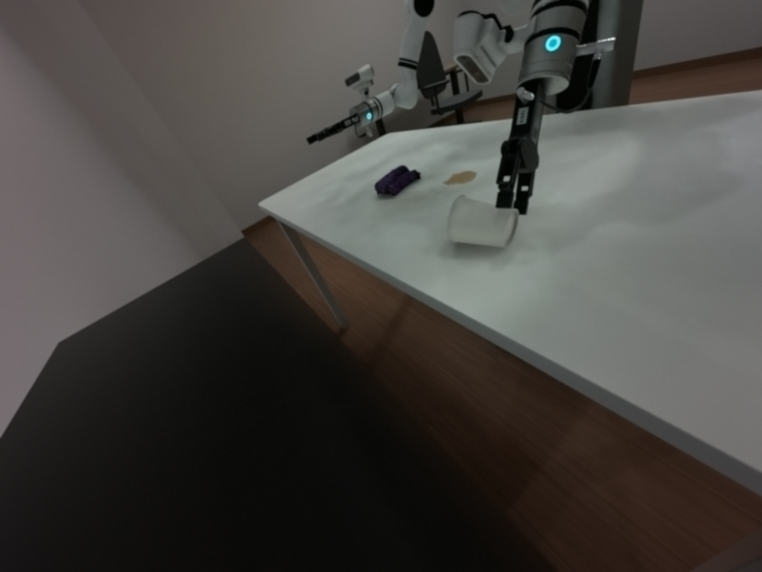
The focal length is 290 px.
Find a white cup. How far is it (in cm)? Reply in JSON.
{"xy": [461, 221], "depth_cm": 40.0}
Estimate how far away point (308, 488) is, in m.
0.97
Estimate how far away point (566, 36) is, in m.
0.31
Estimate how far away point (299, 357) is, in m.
1.48
